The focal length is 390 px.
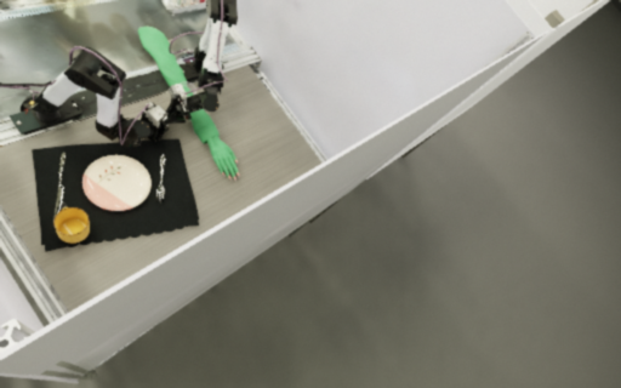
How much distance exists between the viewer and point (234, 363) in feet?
6.473

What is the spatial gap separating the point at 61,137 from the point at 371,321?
1.913 metres

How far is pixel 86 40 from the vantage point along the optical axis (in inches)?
59.22

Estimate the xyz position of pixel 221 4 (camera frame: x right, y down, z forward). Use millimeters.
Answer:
(-291, -619, 1260)

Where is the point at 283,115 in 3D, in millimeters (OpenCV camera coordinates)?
(-125, -359, 1773)

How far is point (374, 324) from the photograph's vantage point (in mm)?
2402

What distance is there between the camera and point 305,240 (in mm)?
2433

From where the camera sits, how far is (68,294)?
3.766 ft

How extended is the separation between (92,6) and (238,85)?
64.8cm

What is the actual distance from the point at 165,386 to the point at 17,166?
1171mm

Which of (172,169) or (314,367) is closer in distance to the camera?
(172,169)

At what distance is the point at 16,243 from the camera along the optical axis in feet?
3.788

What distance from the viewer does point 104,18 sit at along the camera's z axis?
5.178 feet

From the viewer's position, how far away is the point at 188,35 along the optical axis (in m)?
1.725

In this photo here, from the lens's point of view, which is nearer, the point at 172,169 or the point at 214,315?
the point at 172,169

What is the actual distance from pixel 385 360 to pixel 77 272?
5.935ft

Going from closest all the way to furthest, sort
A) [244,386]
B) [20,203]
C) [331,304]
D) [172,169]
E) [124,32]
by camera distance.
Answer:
[20,203], [172,169], [124,32], [244,386], [331,304]
